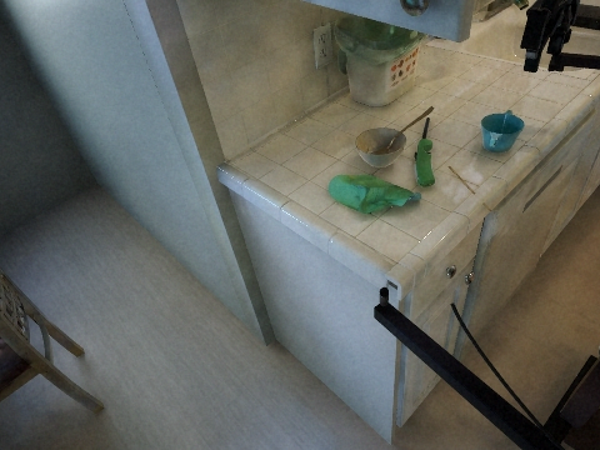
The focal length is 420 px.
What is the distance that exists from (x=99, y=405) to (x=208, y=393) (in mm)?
426

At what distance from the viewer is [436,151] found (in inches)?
42.54

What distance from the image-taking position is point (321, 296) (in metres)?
1.157

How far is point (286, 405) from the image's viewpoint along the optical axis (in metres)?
1.579

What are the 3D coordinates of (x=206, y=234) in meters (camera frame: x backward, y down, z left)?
(-1.497, 0.033, 0.334)

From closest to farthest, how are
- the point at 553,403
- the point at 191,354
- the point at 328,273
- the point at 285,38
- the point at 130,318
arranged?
1. the point at 328,273
2. the point at 285,38
3. the point at 553,403
4. the point at 191,354
5. the point at 130,318

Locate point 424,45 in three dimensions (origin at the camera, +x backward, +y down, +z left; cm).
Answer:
(-156.6, -67.2, -46.6)

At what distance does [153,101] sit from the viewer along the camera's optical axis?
1.147 metres

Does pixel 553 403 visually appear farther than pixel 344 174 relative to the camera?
Yes

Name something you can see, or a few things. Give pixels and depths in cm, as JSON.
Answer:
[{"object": "green lighter", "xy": [421, 156], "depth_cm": 103.8}, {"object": "dining chair", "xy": [3, 344], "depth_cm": 139.7}, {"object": "blue cup", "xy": [500, 130], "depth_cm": 107.1}, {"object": "bowl", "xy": [380, 140], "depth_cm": 109.5}, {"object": "towel", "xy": [364, 188], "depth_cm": 95.7}]

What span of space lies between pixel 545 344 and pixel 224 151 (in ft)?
4.643

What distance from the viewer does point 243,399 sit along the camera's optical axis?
1619 mm

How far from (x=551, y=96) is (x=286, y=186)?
814mm

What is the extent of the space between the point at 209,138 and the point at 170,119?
0.396ft

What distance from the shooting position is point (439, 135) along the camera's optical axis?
1132 millimetres

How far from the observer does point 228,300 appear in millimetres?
1849

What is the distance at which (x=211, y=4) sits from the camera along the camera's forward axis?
0.947 m

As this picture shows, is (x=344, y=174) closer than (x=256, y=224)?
Yes
